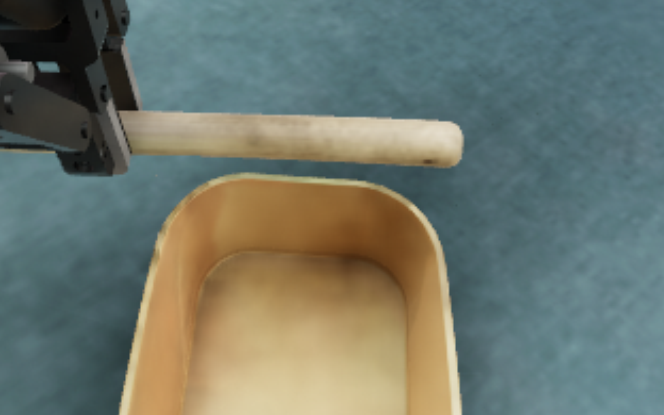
the drumstick @ column 279, row 143 observed depth (centimeters): 24.8
distance the point at column 616, row 392 to the drumstick @ column 279, row 143 (centimeters): 18.9
estimated depth of the point at column 616, row 392 (centimeters): 33.6
the point at column 462, row 198 observed depth (centimeters): 38.5
camera depth of the point at column 18, row 190 (centimeters): 38.0
